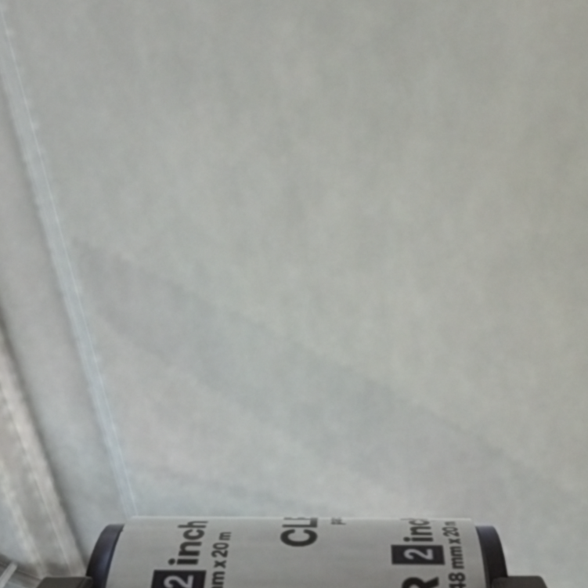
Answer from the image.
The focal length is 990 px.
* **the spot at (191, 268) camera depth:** 206 millimeters
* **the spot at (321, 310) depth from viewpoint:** 199 millimeters
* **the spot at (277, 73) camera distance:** 167 millimeters
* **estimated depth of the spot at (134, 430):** 252 millimeters
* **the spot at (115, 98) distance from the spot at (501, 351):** 85 millimeters
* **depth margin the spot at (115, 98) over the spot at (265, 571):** 54 millimeters
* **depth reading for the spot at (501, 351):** 187 millimeters
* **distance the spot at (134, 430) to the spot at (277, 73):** 117 millimeters
